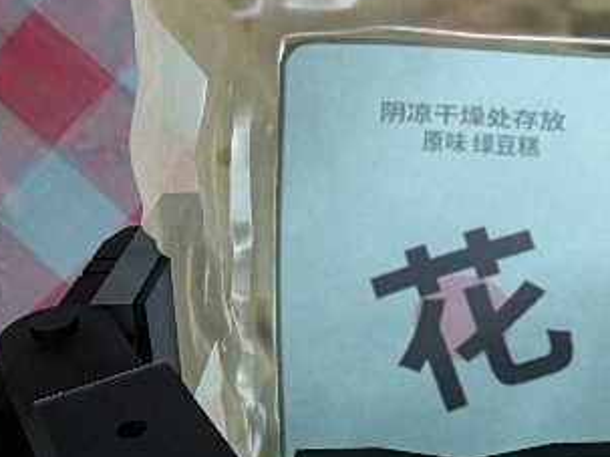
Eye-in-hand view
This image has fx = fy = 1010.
The estimated depth of pixel x=321, y=329 from the camera is twelve centimetres.
The depth of pixel x=445, y=417 is twelve centimetres.
Along the camera's viewing axis, pixel x=333, y=389 is twelve centimetres out.
The camera sees pixel x=484, y=323 at a depth of twelve centimetres.
The distance between the lens and pixel x=542, y=75 is eleven centimetres.
